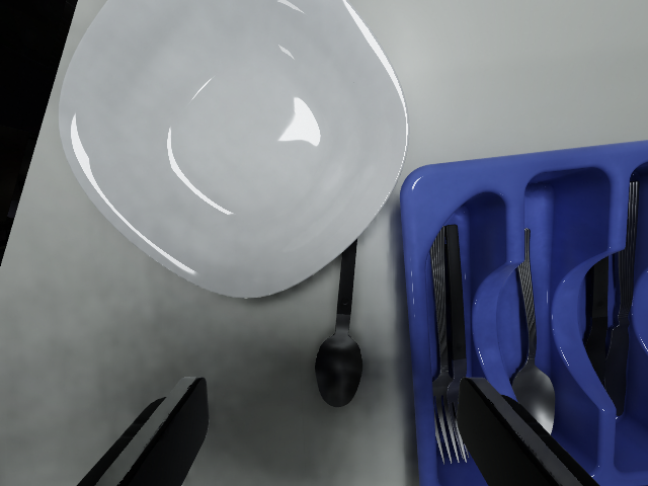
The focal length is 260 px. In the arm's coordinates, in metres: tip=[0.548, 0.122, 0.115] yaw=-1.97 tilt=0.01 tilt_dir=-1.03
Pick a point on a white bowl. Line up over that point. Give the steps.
White bowl: at (195, 179)
Where the gripper would land: (326, 282)
Error right in the image ≈ -0.103 m
Error up in the image ≈ 0.086 m
Image right, in the arm's axes = (cos(yaw), sin(yaw)) = (cos(-1.97), sin(-1.97)) = (-0.389, -0.921)
Image up, in the arm's axes = (-sin(yaw), cos(yaw)) = (0.921, -0.389)
Move = error right × image right + error up × image up = -0.103 × (-0.389, -0.921) + 0.086 × (0.921, -0.389) = (0.119, 0.061) m
Target = tip + move = (0.548, 0.122) + (0.119, 0.061) = (0.667, 0.183) m
Distance to move = √(0.119² + 0.061²) = 0.134 m
Lined up already (within 0.02 m)? 0.134 ≥ 0.02, so no
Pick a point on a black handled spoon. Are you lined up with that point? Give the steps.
Black handled spoon: at (336, 371)
Where the gripper would land: (326, 282)
Error right in the image ≈ 0.008 m
Error up in the image ≈ -0.078 m
Image right, in the arm's axes = (cos(yaw), sin(yaw)) = (cos(-1.97), sin(-1.97)) = (-0.389, -0.921)
Image up, in the arm's axes = (-sin(yaw), cos(yaw)) = (0.921, -0.389)
Move = error right × image right + error up × image up = 0.008 × (-0.389, -0.921) + (-0.078) × (0.921, -0.389) = (-0.075, 0.023) m
Target = tip + move = (0.548, 0.122) + (-0.075, 0.023) = (0.473, 0.145) m
Distance to move = √((-0.075)² + 0.023²) = 0.078 m
Lined up (within 0.02 m)? 0.078 ≥ 0.02, so no
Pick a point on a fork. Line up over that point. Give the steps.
Fork: at (434, 250)
Where the gripper would land: (326, 282)
Error right in the image ≈ 0.088 m
Error up in the image ≈ 0.028 m
Image right, in the arm's axes = (cos(yaw), sin(yaw)) = (cos(-1.97), sin(-1.97)) = (-0.389, -0.921)
Image up, in the arm's axes = (-sin(yaw), cos(yaw)) = (0.921, -0.389)
Move = error right × image right + error up × image up = 0.088 × (-0.389, -0.921) + 0.028 × (0.921, -0.389) = (-0.008, -0.092) m
Target = tip + move = (0.548, 0.122) + (-0.008, -0.092) = (0.540, 0.030) m
Distance to move = √((-0.008)² + (-0.092)²) = 0.092 m
Lined up already (within 0.02 m)? 0.092 ≥ 0.02, so no
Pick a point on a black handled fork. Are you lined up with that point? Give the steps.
Black handled fork: at (457, 334)
Where the gripper would land: (326, 282)
Error right in the image ≈ 0.108 m
Error up in the image ≈ -0.041 m
Image right, in the arm's axes = (cos(yaw), sin(yaw)) = (cos(-1.97), sin(-1.97)) = (-0.389, -0.921)
Image up, in the arm's axes = (-sin(yaw), cos(yaw)) = (0.921, -0.389)
Move = error right × image right + error up × image up = 0.108 × (-0.389, -0.921) + (-0.041) × (0.921, -0.389) = (-0.080, -0.084) m
Target = tip + move = (0.548, 0.122) + (-0.080, -0.084) = (0.468, 0.038) m
Distance to move = √((-0.080)² + (-0.084)²) = 0.116 m
Lined up (within 0.02 m)? 0.116 ≥ 0.02, so no
